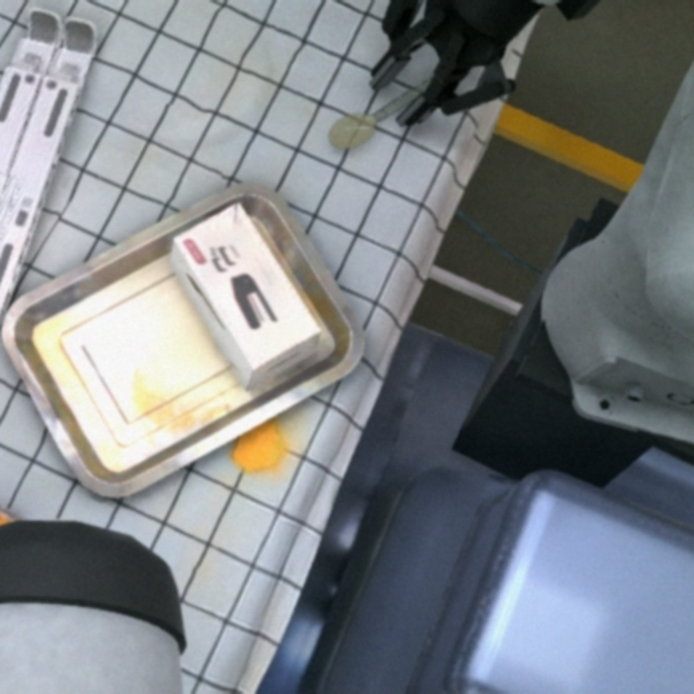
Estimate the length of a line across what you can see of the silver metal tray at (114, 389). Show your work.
Physical size ≈ 26.0 cm
Opposite edges: (40, 415), (322, 260)
Apparent size = √((322 − 40)² + (415 − 260)²) = 322 px
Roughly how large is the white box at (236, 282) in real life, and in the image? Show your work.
Physical size ≈ 13.3 cm
Opposite edges: (201, 223), (287, 367)
Apparent size = √((287 − 201)² + (367 − 223)²) = 168 px
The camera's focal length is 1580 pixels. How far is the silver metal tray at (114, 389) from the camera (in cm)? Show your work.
Depth = focal length × physical size ÷ apparent size = 1580 × 26.0 ÷ 322 = 127.6 cm
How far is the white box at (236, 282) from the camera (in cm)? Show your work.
Depth = focal length × physical size ÷ apparent size = 1580 × 13.3 ÷ 168 = 125.1 cm
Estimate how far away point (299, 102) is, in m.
1.353
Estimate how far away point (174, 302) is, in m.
1.291
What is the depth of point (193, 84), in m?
1.352
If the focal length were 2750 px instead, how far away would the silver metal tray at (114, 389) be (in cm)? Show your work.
Depth = focal length × physical size ÷ apparent size = 2750 × 26.0 ÷ 322 = 222.0 cm
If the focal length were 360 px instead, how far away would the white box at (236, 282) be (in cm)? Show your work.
Depth = focal length × physical size ÷ apparent size = 360 × 13.3 ÷ 168 = 28.5 cm
